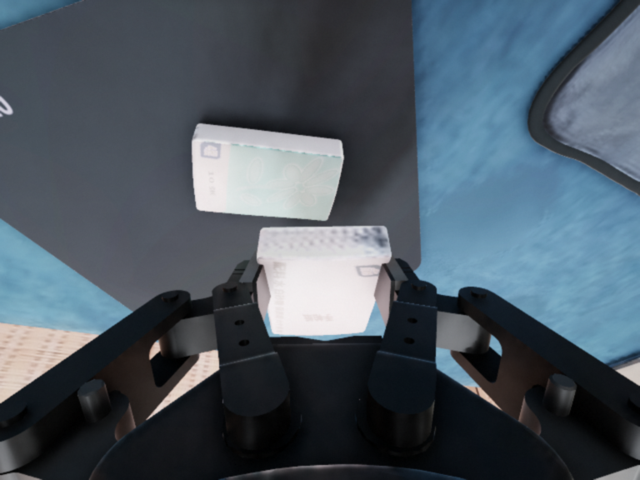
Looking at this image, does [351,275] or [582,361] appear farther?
[351,275]

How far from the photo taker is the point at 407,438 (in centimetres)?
5.6

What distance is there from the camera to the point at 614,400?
0.066m

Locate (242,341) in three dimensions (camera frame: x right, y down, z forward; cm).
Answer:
(-1.8, 2.4, 7.8)

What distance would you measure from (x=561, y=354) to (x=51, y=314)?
1.377 ft

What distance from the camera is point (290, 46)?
0.505ft

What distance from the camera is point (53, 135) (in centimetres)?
18.4

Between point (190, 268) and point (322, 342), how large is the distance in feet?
0.724

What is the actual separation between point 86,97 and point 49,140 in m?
0.041

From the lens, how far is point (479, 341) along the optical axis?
0.350 feet

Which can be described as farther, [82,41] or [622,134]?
[622,134]

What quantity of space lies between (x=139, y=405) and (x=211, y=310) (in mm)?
32

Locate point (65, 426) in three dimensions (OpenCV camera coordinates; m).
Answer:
(-0.053, 0.039, 0.068)

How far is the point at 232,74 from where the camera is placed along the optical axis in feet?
0.533

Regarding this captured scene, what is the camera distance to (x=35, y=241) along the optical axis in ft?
0.811

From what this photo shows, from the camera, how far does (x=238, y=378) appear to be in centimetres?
6.2

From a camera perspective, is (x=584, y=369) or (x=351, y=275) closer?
(x=584, y=369)

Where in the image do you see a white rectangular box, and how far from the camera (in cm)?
(333, 292), 15.1 cm
